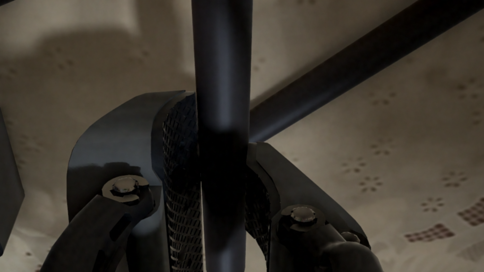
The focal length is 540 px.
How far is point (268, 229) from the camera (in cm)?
12.9
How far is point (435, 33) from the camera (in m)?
0.178
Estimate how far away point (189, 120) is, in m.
0.130
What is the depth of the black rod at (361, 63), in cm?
19.4
